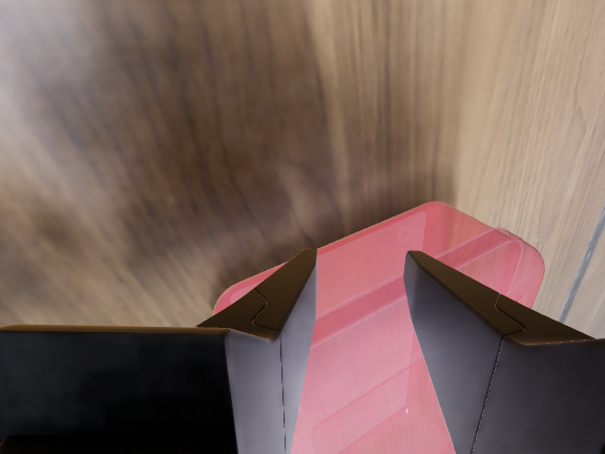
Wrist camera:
[request] What is the Euclidean distance between point column 320, row 238 and point column 200, row 413 (cm)?
[reply] Approx. 10.6 centimetres
[request] Check whether point column 320, row 238 lies at a greater depth than point column 324, row 44.
[reply] Yep
[request] Depth check: is point column 6, row 185 in front of point column 200, row 413 from the camera's point of view?
[reply] Nope
[request] Let me know the depth of point column 472, row 136. I need it in cm.
[reply] Approx. 15.5 centimetres
[request] Out of point column 193, row 123 and point column 405, row 117, which one is the farther away?
[reply] Point column 405, row 117
